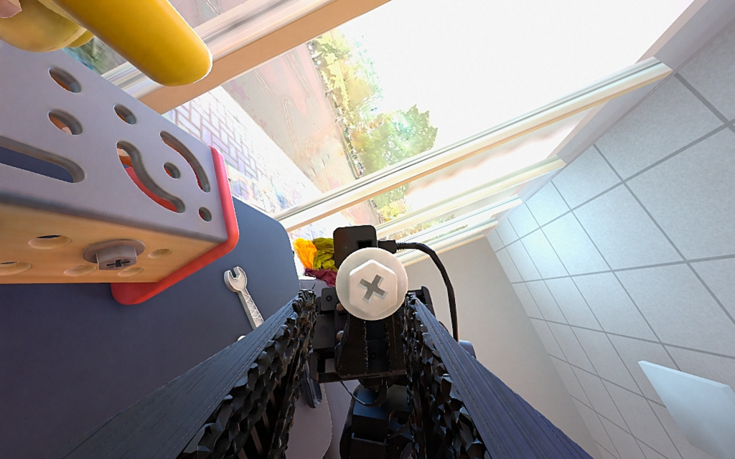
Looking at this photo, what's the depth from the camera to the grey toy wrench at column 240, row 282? Around 47.2 cm.
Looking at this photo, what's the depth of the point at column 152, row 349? Around 28.9 cm.
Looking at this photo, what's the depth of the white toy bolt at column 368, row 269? Around 10.2 cm.
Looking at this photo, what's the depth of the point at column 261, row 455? Around 6.3 cm.
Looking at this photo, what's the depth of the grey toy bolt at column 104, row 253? Around 17.6 cm.
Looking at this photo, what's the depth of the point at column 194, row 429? Around 3.6 cm.
